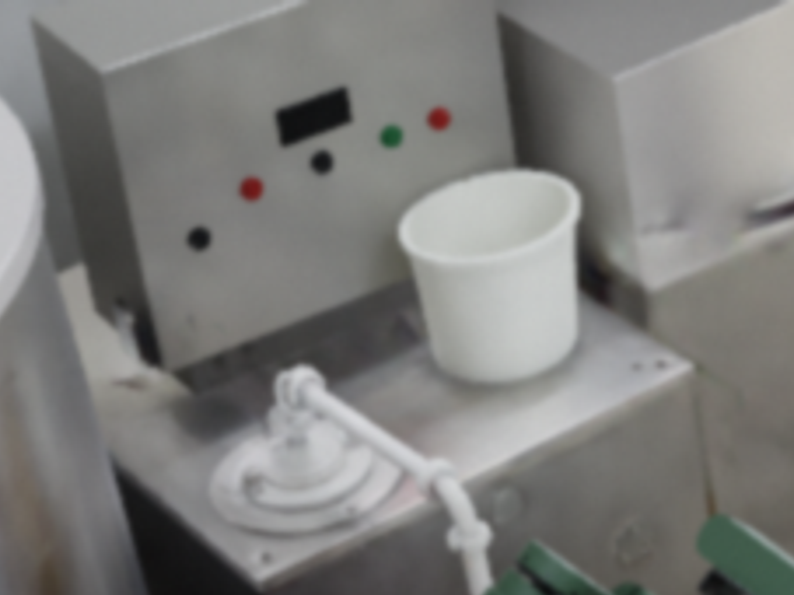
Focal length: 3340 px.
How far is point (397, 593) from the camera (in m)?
4.172
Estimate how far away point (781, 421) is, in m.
4.615
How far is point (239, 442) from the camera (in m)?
4.248
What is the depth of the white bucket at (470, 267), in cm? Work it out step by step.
Actual span ~ 27.7 cm
Opposite edges: (489, 172), (489, 381)
Apparent span = 381 - 172 = 209 px
Depth = focal length * actual span / apparent span = 3340 * 27.7 / 209 = 442.7 cm
